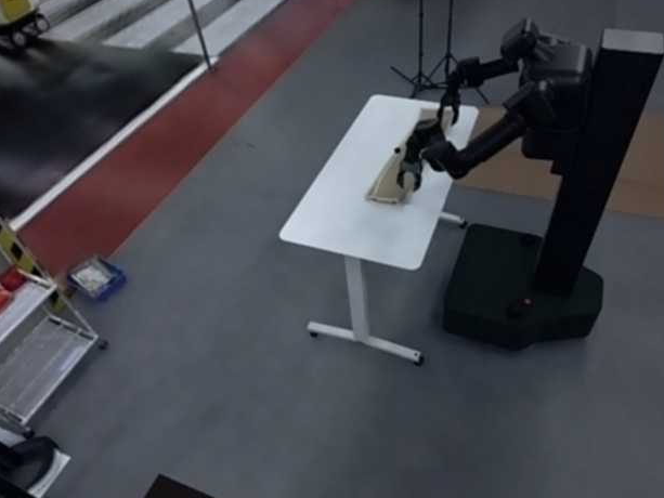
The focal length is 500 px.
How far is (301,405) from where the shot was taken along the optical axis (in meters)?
2.399

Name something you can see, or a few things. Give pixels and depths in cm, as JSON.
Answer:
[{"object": "open container", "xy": [95, 292], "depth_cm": 302.8}, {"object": "rack", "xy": [56, 348], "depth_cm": 270.8}]

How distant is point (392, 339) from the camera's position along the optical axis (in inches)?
102.01

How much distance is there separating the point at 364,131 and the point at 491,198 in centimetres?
116.2

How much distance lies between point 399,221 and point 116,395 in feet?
5.461

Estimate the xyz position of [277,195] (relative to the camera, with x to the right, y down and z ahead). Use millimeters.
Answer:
(-374, -373, 3522)

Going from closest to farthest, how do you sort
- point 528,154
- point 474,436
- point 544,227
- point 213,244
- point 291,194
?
point 528,154 < point 474,436 < point 544,227 < point 213,244 < point 291,194

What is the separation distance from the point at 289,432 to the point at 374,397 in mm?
419

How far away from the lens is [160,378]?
8.534 ft

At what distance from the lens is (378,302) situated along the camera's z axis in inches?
108.97

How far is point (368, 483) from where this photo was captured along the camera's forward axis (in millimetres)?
2113

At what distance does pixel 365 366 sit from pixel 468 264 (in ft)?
2.364

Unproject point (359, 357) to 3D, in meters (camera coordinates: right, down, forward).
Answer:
(0.139, 0.551, 2.540)

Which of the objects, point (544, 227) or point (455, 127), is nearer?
point (455, 127)

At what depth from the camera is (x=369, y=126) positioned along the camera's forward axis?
2.574 m

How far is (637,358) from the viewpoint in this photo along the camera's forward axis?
7.686 ft

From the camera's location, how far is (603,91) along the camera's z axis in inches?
61.68
